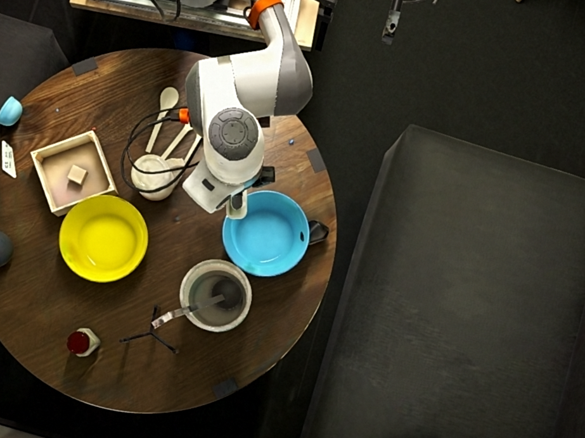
Measured in 3D, the distance from the blue bowl located at 266,248 to the yellow bowl located at 116,243 is 1.0 feet.
The depth of the metal utensil located at 222,292 is 5.6 feet.
Measured from the camera, the farther of the yellow bowl located at 116,243 and the spot at pixel 2,378 is the spot at pixel 2,378.
Comparing the light wooden box located at 57,162 and the spot at pixel 317,409, the smaller distance from the camera belongs to the light wooden box located at 57,162.
Along the camera's viewing axis, the light blue measuring scoop located at 13,110 is 5.6 feet out.
Looking through the camera, the blue bowl located at 266,248 is about 5.7 feet away.
Ranking the spot at pixel 229,152 and the spot at pixel 147,264 by depth, the farther comes out as the spot at pixel 147,264.
